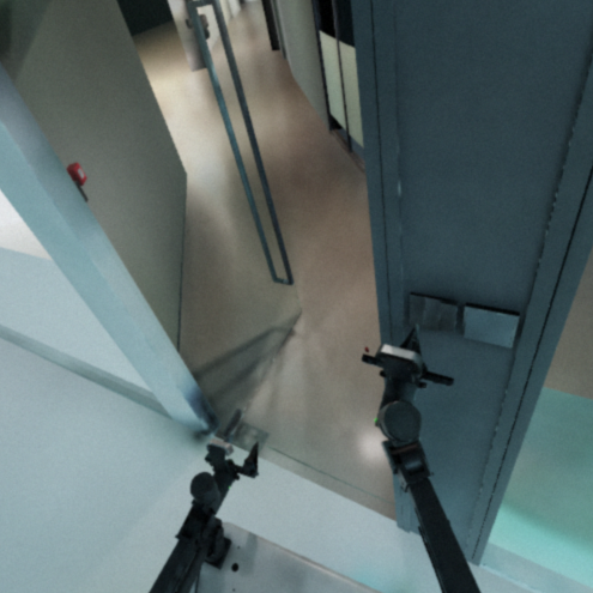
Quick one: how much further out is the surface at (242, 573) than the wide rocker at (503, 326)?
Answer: 365 millimetres
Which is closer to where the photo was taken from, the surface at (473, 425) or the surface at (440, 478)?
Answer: the surface at (473, 425)
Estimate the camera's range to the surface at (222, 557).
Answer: 1098 millimetres
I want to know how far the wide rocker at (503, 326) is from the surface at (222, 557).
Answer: 931 millimetres
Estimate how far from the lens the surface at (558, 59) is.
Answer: 423 millimetres
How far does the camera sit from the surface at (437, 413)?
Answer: 1036 millimetres
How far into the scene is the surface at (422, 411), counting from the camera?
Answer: 1061 millimetres
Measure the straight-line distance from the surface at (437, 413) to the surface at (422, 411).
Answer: 40 millimetres
